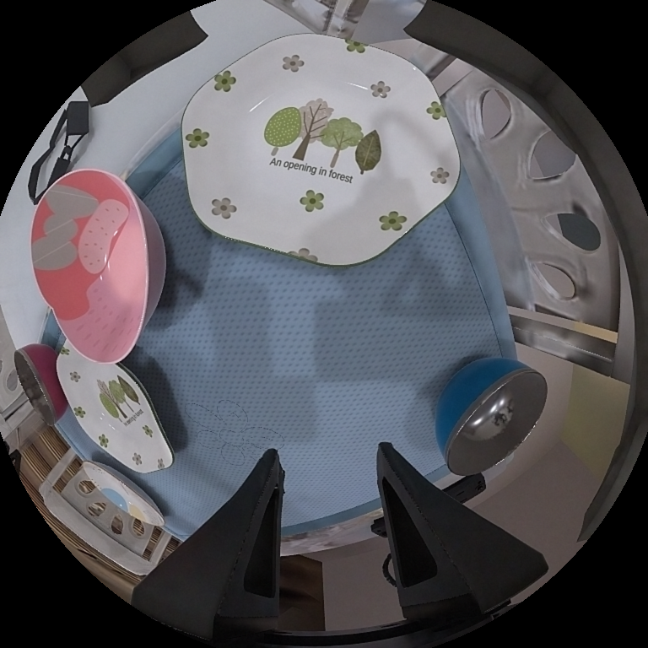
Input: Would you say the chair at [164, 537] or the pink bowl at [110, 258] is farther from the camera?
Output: the chair
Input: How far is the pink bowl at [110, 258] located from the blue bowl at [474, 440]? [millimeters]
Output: 406 mm
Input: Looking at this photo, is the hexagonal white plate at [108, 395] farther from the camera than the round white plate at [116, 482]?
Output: no
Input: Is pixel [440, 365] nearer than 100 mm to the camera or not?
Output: no
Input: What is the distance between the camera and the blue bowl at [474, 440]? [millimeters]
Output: 198 mm
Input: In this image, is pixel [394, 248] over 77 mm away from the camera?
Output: yes
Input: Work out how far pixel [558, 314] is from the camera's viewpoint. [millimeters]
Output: 170 mm
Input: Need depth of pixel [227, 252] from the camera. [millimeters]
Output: 161 mm
